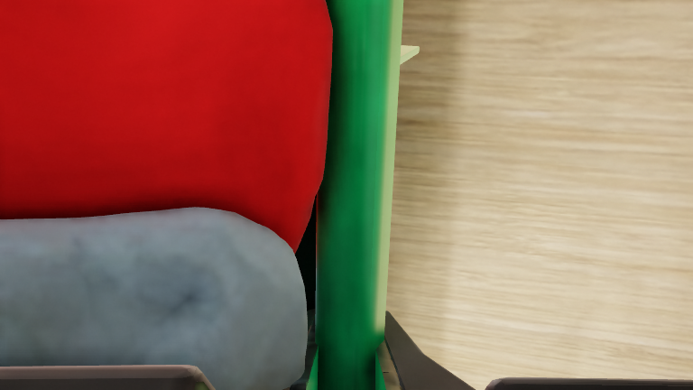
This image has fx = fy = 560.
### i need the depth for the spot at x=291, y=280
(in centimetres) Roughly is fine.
about 8cm

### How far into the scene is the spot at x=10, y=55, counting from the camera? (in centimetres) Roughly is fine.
about 6cm

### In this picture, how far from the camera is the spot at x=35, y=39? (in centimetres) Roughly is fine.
about 6cm

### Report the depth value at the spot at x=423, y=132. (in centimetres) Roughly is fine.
about 19cm

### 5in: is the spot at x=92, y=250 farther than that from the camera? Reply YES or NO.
NO

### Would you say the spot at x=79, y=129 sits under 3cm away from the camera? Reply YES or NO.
NO

